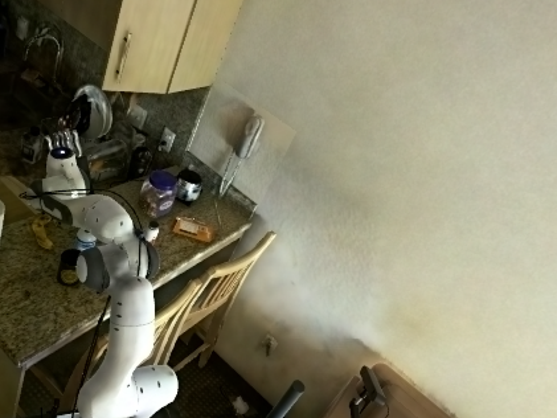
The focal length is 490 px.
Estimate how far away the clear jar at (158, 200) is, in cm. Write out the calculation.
Actual size ≈ 14.4 cm
Edges: (139, 194), (171, 205)
Apparent size = √((171 − 139)² + (205 − 194)²) = 34 px
Distance from the camera = focal length × actual size / apparent size = 490 × 14.4 / 34 = 207.5 cm
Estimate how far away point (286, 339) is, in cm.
239.5
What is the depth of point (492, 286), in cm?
176.2
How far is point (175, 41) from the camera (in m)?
1.849
